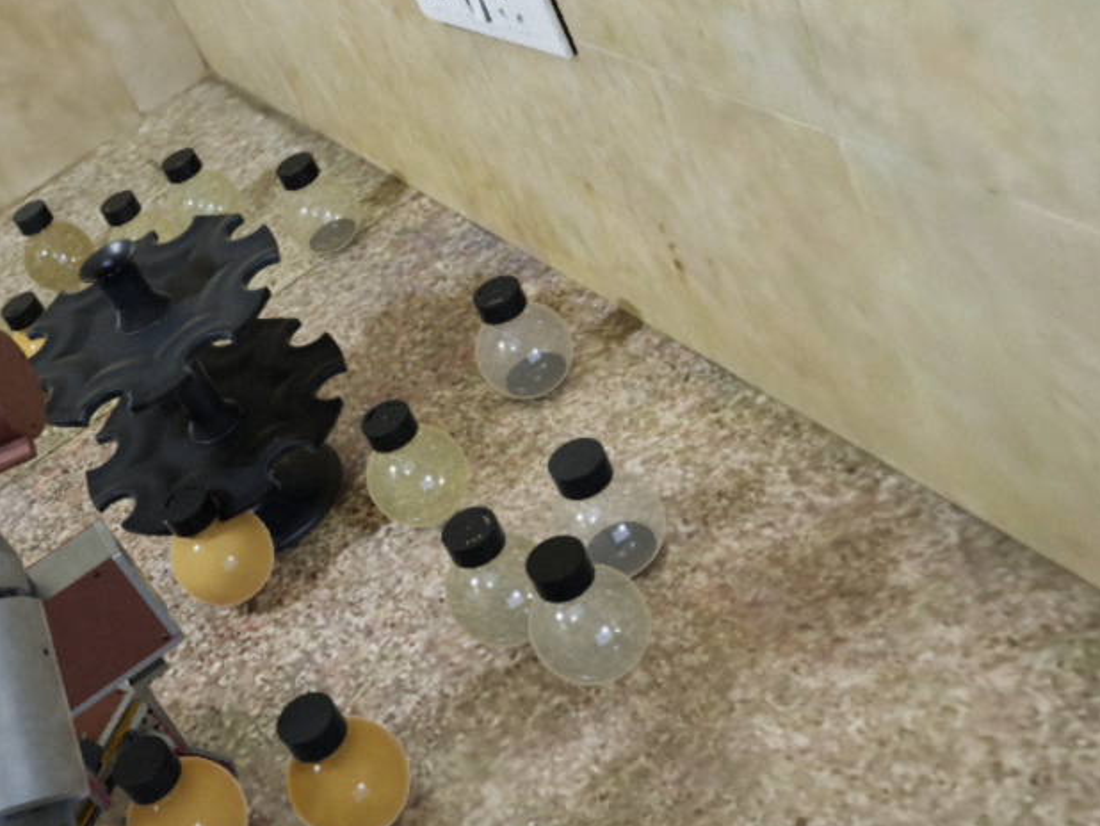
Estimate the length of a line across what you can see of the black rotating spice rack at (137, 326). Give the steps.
True size ~ 28.8 cm
Edges: (110, 242), (287, 548)
Size in the image = sqrt((287 - 110)**2 + (548 - 242)**2) = 354 px
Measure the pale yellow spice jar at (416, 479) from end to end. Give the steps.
True size ~ 8.0 cm
Edges: (375, 504), (464, 452)
Size in the image = sqrt((464 - 375)**2 + (504 - 452)**2) = 103 px
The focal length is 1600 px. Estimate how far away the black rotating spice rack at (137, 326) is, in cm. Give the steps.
Depth = focal length * true size / size in the image = 1600 * 28.8 / 354 = 130.2 cm
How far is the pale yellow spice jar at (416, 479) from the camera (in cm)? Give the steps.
Depth = focal length * true size / size in the image = 1600 * 8.0 / 103 = 124.3 cm
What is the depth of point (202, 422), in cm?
130.8
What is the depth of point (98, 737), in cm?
112.2
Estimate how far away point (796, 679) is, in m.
1.01
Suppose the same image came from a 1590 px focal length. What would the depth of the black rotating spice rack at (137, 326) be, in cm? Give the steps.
Depth = focal length * true size / size in the image = 1590 * 28.8 / 354 = 129.4 cm
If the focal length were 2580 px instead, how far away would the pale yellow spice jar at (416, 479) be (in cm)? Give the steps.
Depth = focal length * true size / size in the image = 2580 * 8.0 / 103 = 200.4 cm
